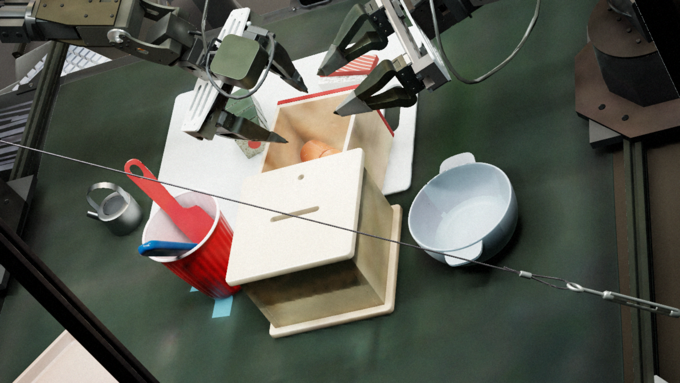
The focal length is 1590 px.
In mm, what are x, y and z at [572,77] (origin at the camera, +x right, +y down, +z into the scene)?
(266, -130, 1816)

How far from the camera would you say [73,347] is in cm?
190.6

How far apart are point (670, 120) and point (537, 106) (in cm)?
19.1

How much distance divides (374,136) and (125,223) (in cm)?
35.7

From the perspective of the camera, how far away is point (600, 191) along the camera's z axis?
1.687 meters

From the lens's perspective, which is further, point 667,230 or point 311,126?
point 311,126

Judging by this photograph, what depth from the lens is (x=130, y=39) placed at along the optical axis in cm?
167.6

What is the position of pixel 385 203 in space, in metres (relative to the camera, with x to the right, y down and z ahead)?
(0.051, 0.013, 1.777)

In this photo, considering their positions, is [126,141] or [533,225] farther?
[126,141]

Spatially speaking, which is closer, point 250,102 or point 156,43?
point 156,43

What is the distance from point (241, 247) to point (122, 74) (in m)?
0.594

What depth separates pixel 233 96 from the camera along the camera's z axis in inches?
65.35

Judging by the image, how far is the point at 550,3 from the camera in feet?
6.286

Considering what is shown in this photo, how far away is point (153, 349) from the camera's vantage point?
184.3 centimetres

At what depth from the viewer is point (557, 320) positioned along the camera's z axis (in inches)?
63.06

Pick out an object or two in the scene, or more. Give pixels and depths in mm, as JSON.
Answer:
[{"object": "grey bowl", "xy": [487, 218], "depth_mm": 1730}, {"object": "silver metal container", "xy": [126, 221], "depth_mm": 1982}, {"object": "blue utensil", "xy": [152, 247], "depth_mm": 1700}]

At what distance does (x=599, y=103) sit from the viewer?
1.728 meters

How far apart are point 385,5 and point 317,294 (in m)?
0.319
